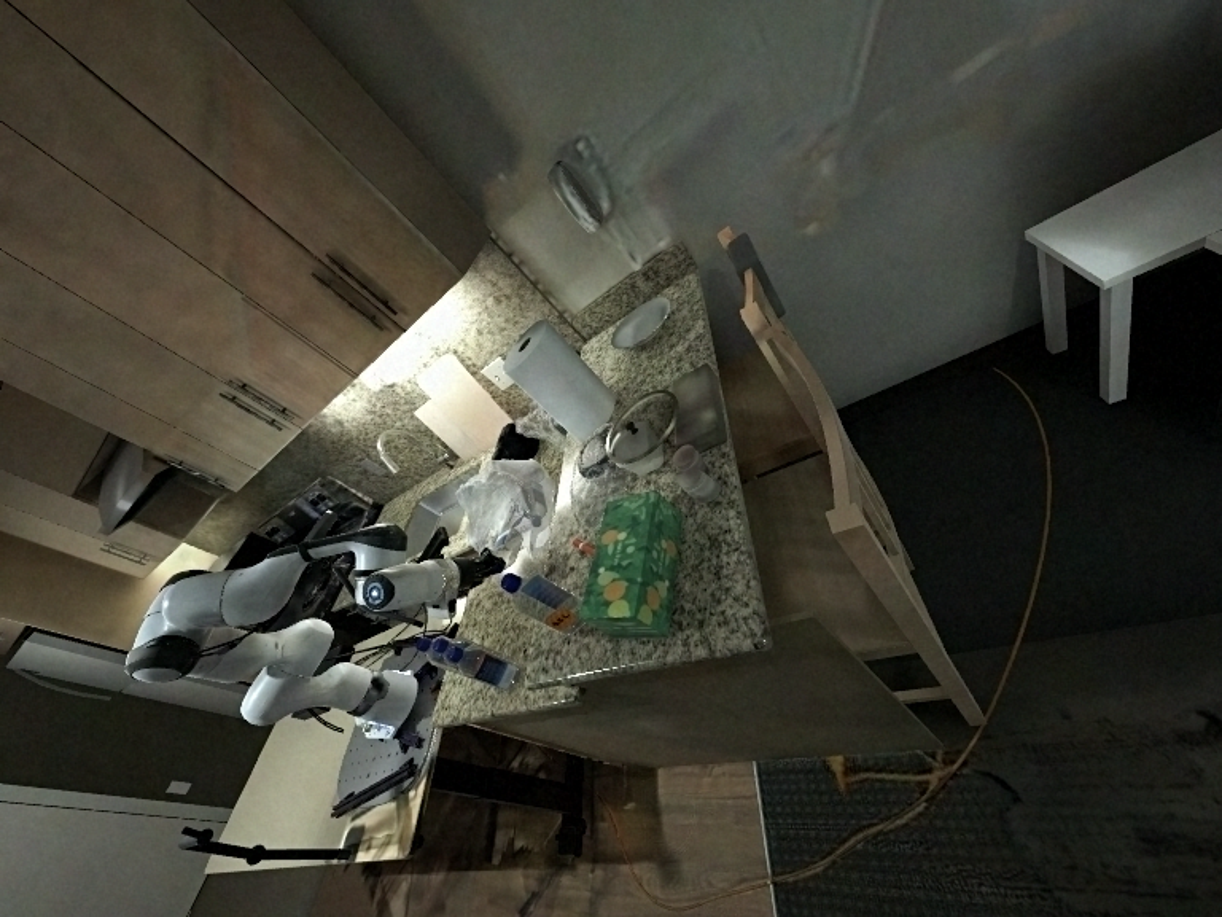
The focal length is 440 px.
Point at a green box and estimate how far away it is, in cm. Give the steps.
Position in the image: (648, 580)
Opposite edges: (621, 638), (639, 493)
Size in pixels = √((639 − 621)² + (638 − 493)²) = 146 px
Real size ≈ 24.6 cm
Distance from the camera = focal length × real size / size in pixels = 440 × 24.6 / 146 = 74.1 cm
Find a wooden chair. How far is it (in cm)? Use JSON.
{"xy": [820, 515], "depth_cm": 99.4}
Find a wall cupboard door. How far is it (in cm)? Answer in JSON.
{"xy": [182, 67], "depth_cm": 86.2}
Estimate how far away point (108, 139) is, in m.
0.958
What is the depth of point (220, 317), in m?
1.271
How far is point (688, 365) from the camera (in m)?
1.108
